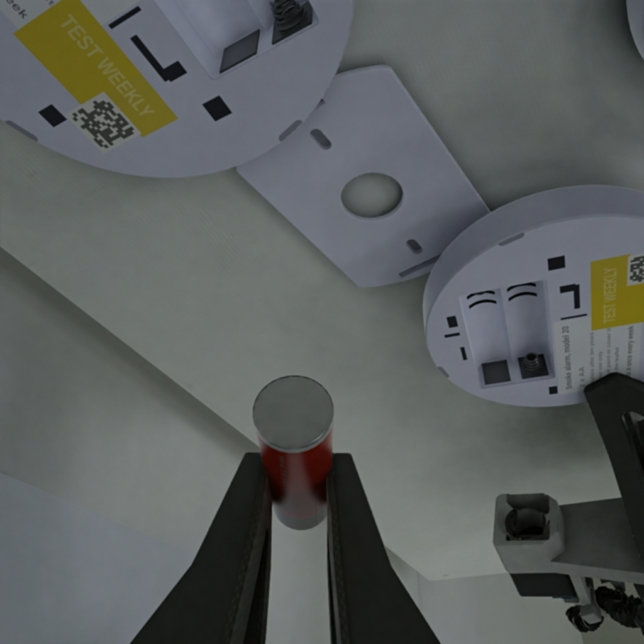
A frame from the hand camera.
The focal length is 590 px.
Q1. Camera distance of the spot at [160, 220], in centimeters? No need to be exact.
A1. That's 22 centimeters.

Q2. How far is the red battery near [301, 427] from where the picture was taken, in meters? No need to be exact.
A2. It's roughly 0.10 meters from the lens.

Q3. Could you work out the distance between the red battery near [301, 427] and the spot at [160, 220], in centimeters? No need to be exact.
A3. 15 centimeters

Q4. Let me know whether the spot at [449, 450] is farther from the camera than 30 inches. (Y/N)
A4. N

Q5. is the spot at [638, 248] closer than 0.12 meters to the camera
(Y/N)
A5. N

